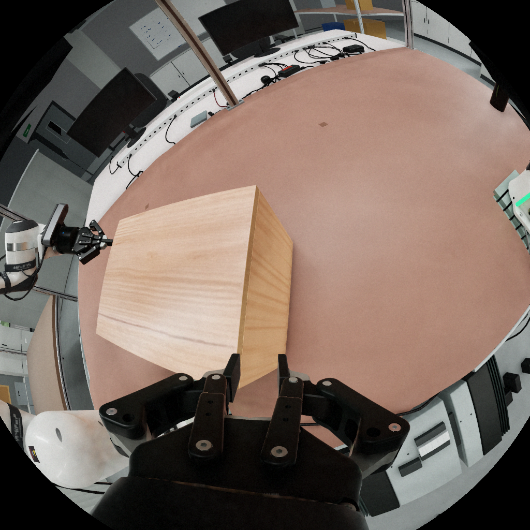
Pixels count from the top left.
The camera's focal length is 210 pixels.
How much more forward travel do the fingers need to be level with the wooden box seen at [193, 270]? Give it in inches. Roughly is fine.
4 in
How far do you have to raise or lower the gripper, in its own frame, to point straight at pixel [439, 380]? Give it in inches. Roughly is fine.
down by 6 in
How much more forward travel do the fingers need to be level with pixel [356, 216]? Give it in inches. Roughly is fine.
11 in
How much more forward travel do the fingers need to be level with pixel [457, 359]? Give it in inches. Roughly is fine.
5 in
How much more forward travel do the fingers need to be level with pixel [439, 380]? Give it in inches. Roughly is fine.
5 in
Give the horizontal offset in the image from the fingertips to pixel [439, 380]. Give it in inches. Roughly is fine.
right by 13 in
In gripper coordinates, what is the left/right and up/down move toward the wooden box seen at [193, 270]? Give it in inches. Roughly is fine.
left by 4 in; up by 3 in
